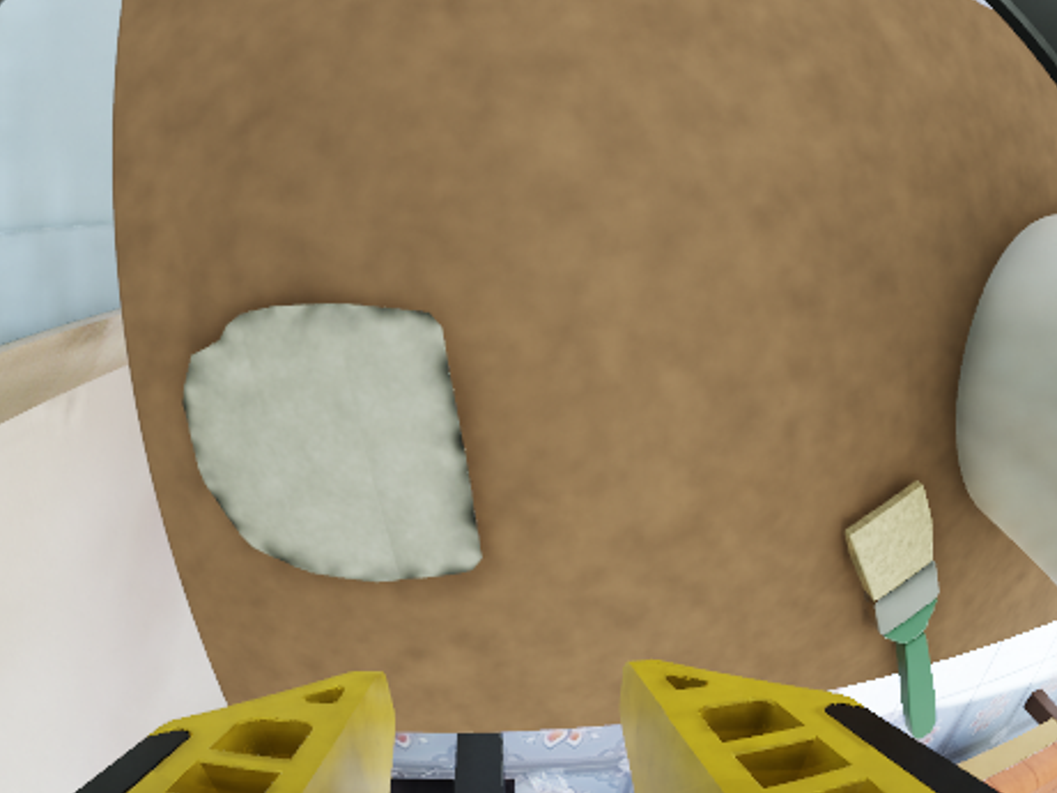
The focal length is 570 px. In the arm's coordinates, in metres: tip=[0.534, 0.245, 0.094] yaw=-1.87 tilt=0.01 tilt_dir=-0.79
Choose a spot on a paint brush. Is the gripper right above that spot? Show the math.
Paint brush: pixel (881, 564)
Where the gripper would land: (496, 443)
Gap right in the image ≈ 0.171 m
Gap up in the image ≈ -0.062 m
Image right, in the arm's axes = (cos(yaw), sin(yaw)) = (cos(-1.87), sin(-1.87)) = (-0.295, -0.956)
Image up, in the arm's axes = (-sin(yaw), cos(yaw)) = (0.956, -0.295)
Move = gap right × image right + gap up × image up = 0.171 × (-0.295, -0.956) + (-0.062) × (0.956, -0.295) = (-0.110, -0.145) m
New position = tip + move = (0.534, 0.245) + (-0.110, -0.145) = (0.424, 0.100) m
Length of the move = √((-0.110)² + (-0.145)²) = 0.182 m
Lined up (within 0.02 m)? 0.182 ≥ 0.02, so no
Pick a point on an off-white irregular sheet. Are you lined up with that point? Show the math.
Off-white irregular sheet: pixel (334, 382)
Where the gripper would land: (496, 443)
Gap right in the image ≈ -0.055 m
Gap up in the image ≈ 0.026 m
Image right, in the arm's axes = (cos(yaw), sin(yaw)) = (cos(-1.87), sin(-1.87)) = (-0.295, -0.956)
Image up, in the arm's axes = (-sin(yaw), cos(yaw)) = (0.956, -0.295)
Move = gap right × image right + gap up × image up = -0.055 × (-0.295, -0.956) + 0.026 × (0.956, -0.295) = (0.041, 0.045) m
New position = tip + move = (0.534, 0.245) + (0.041, 0.045) = (0.575, 0.290) m
Length of the move = √(0.041² + 0.045²) = 0.061 m
Lined up (within 0.02 m)? 0.061 ≥ 0.02, so no
